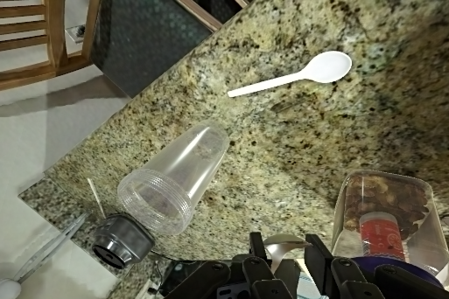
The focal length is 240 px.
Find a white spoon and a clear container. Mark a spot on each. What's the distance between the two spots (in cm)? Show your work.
White spoon: pixel (326, 67), depth ≈ 30.1 cm
Clear container: pixel (181, 163), depth ≈ 31.8 cm
Gap in the image plane ≈ 21.8 cm
Depth gap = 31.8 - 30.1 = 1.7 cm
Straight-line distance = √(gap in the image plane² + depth gap²) = √(21.8² + 1.7²) = 21.9 cm
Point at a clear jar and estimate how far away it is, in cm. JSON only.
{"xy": [361, 216], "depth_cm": 29.9}
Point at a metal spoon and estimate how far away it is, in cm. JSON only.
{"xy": [285, 242], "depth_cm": 13.0}
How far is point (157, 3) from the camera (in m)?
0.669
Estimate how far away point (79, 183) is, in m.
0.777
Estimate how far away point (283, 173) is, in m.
0.435
